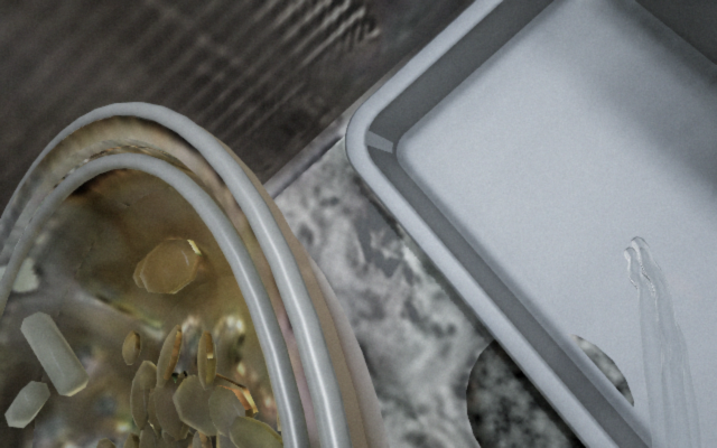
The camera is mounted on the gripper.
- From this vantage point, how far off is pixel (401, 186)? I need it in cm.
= 29.3
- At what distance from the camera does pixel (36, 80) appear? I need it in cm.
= 18.0
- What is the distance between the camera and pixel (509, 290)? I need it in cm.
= 28.3
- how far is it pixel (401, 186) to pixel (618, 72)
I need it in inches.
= 5.7
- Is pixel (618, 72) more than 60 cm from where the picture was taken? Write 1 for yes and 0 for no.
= 0
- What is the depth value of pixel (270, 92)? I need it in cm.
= 26.7
